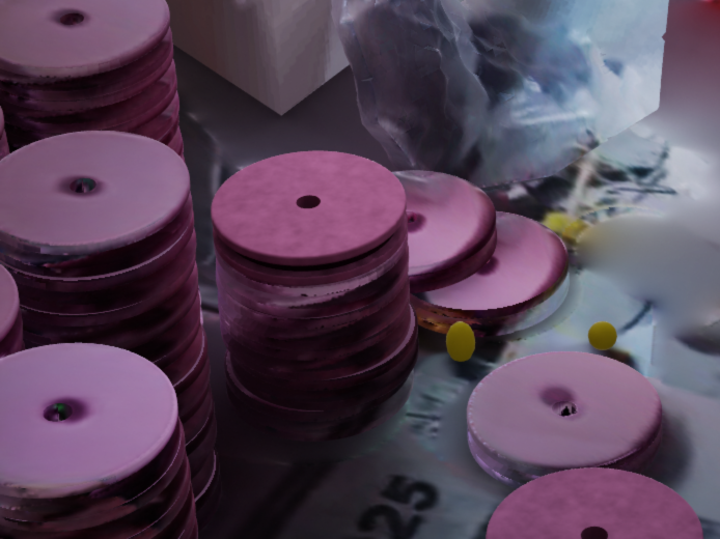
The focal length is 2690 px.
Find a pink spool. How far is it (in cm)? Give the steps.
Pixel: (292, 222)
Edge pixels: (211, 218), (407, 218)
Apparent span = 407 − 211 = 196 px
Real span ≈ 8.7 cm
Distance = focal length × real span ÷ apparent span = 2690 × 8.7 ÷ 196 = 119.4 cm
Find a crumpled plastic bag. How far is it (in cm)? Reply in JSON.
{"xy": [543, 95], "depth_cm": 142.2}
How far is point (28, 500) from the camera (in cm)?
96.4
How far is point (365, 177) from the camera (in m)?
1.22
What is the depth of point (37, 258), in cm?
108.4
